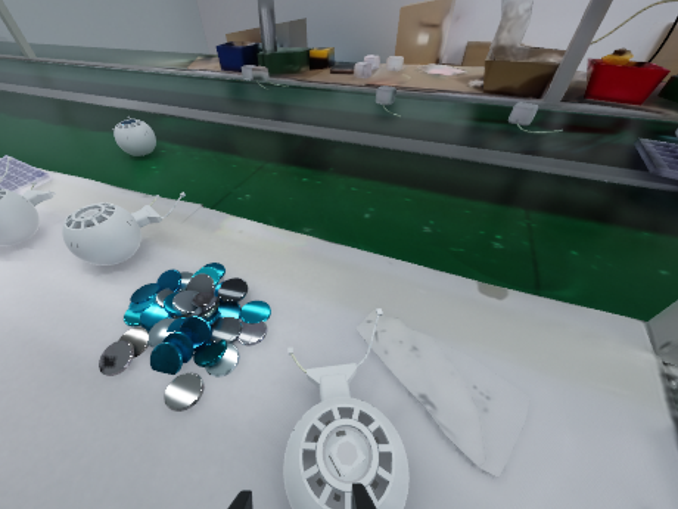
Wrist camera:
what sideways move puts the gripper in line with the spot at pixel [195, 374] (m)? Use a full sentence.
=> The side-to-side move that centers the gripper on the spot at pixel [195, 374] is 0.09 meters to the left.
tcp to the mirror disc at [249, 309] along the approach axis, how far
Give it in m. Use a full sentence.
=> Depth-wise, along the approach, the mirror disc at [249, 309] lies in front of the fingers by 0.18 meters.
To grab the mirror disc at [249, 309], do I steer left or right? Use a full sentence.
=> Horizontally, the mirror disc at [249, 309] is offset from the gripper to the left.
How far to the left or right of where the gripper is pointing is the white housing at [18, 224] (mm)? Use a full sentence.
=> Measured left/right from the fingertips, the white housing at [18, 224] sits 330 millimeters to the left.
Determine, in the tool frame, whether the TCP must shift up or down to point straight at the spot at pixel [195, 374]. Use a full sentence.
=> In the gripper's frame, pointing straight at the spot at pixel [195, 374] requires the gripper to move down.
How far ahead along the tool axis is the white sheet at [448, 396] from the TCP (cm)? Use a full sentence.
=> Looking down the gripper's axis, the fingertips are behind the white sheet at [448, 396] by 11 centimeters.
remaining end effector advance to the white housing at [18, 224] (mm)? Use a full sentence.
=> The along-axis distance from the fingertips to the white housing at [18, 224] works out to 253 millimeters.
